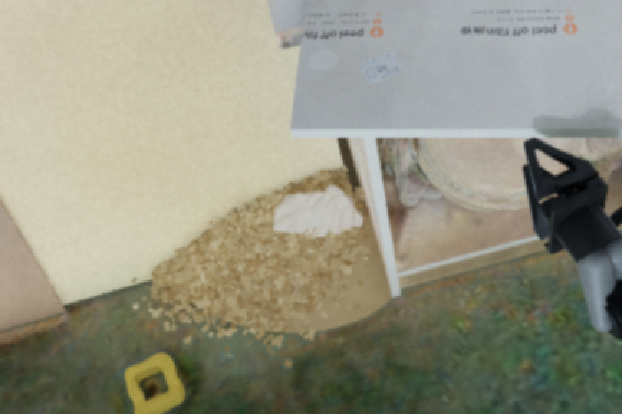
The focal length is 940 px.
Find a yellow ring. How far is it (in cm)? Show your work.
Location: (144, 408)
Endpoints: (141, 362), (165, 410)
Size in the image = √((165 - 141)² + (410 - 362)²) = 54 px
True size ≈ 10.7 cm
Distance from the camera = focal length · true size / size in the image = 940 · 10.7 / 54 = 186.3 cm
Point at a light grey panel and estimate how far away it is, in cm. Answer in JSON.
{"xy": [466, 26], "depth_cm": 117.6}
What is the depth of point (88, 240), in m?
1.893
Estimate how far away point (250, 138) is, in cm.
183.7
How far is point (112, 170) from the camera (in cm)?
181.2
